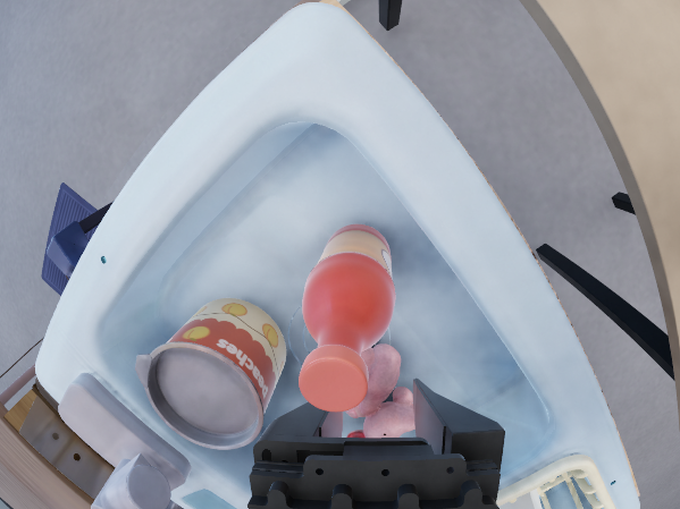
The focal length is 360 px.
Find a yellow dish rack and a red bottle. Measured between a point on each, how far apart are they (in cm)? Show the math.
Yellow dish rack: pixel (581, 461), depth: about 16.3 cm
Red bottle: pixel (329, 303), depth: about 10.7 cm
Offset in the image plane: about 15.5 cm
Depth offset = 16.3 - 10.7 = 5.6 cm
Distance = sqrt(offset in the image plane^2 + depth offset^2) = sqrt(15.5^2 + 5.6^2) = 16.5 cm
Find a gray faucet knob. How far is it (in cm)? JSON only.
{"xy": [147, 495], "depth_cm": 12.8}
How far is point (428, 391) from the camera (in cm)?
17.0
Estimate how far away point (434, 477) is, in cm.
10.2
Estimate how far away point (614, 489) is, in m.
0.190
